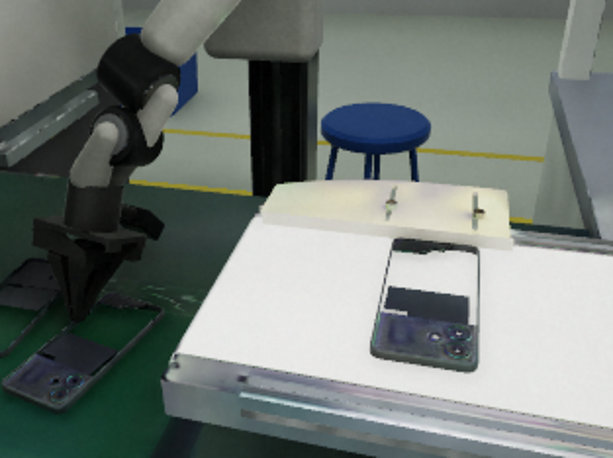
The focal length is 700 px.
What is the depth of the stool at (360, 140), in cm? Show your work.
Physical size ~ 27.3 cm
Edges: (325, 140), (424, 142)
Size in pixels = sqrt((424 - 325)**2 + (142 - 140)**2) = 99 px
Distance = focal length * physical size / size in pixels = 700 * 27.3 / 99 = 193.0 cm
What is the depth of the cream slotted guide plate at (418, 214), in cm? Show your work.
Physical size ~ 23.0 cm
Edges: (270, 194), (509, 221)
Size in pixels = sqrt((509 - 270)**2 + (221 - 194)**2) = 241 px
Distance = focal length * physical size / size in pixels = 700 * 23.0 / 241 = 66.8 cm
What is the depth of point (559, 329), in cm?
53.0
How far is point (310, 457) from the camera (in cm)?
56.4
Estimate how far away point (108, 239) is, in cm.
66.6
